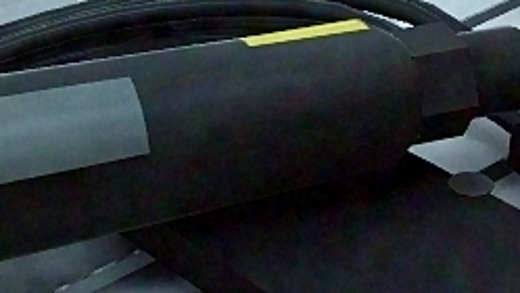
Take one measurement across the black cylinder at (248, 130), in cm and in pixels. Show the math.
Real span ≈ 3.7 cm
Endpoints: (234, 40), (260, 198)
Apparent span = √((260 - 234)² + (198 - 40)²) = 160 px
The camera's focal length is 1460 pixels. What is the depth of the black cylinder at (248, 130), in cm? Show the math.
Distance = focal length × real span / apparent span = 1460 × 3.7 / 160 = 33.8 cm
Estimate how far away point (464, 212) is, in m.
0.338
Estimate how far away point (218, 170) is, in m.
0.324
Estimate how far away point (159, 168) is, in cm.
31.9
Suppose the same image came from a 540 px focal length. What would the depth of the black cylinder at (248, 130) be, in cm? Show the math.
Distance = focal length × real span / apparent span = 540 × 3.7 / 160 = 12.5 cm
